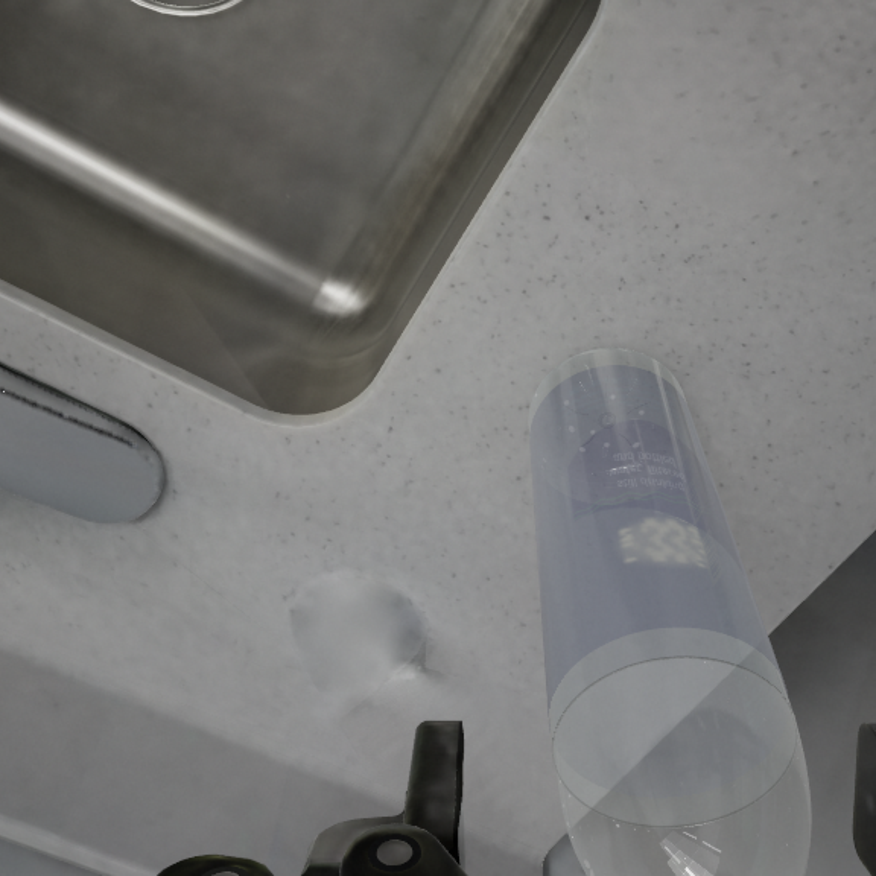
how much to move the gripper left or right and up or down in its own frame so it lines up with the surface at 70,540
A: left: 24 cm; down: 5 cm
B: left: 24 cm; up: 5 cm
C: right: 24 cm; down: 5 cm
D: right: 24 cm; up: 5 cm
A
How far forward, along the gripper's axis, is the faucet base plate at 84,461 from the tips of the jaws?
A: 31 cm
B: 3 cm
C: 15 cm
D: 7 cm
A
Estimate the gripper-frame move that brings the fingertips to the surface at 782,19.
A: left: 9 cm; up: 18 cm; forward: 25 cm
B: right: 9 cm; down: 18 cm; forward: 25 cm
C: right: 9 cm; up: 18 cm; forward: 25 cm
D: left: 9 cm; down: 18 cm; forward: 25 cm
C
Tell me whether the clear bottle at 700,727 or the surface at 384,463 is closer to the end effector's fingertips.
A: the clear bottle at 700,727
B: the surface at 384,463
A
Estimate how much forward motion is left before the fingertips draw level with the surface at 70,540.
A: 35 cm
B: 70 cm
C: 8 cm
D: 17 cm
A
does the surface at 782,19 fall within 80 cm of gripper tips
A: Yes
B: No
A
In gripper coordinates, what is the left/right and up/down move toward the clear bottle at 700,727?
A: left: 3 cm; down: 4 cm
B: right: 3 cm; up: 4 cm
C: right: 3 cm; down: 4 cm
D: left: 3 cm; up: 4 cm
C
